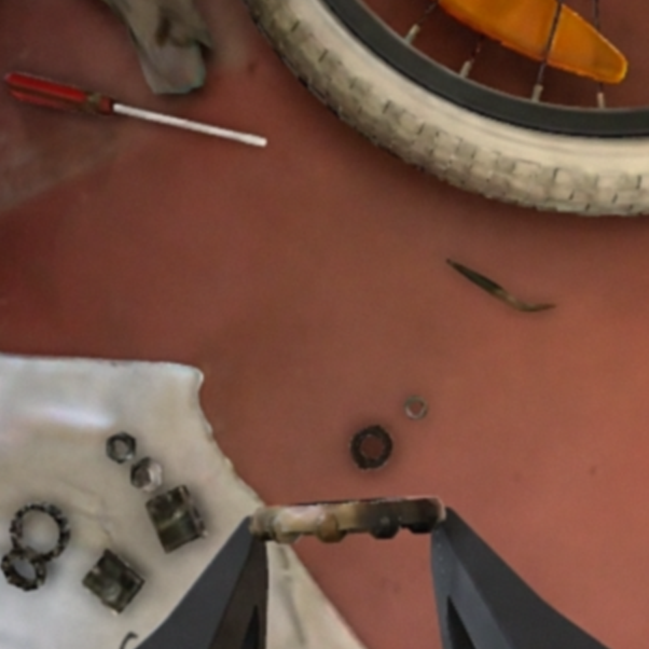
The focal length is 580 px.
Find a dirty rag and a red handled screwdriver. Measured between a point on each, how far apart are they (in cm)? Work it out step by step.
Dirty rag: pixel (170, 34), depth ≈ 28.7 cm
Red handled screwdriver: pixel (34, 90), depth ≈ 29.9 cm
Offset in the image plane ≈ 7.7 cm
Depth offset = 29.9 − 28.7 = 1.2 cm
Straight-line distance = √(offset in the image plane² + depth offset²) = √(7.7² + 1.2²) = 7.8 cm
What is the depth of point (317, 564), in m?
0.308
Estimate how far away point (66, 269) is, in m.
0.314
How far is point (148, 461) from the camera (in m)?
0.306
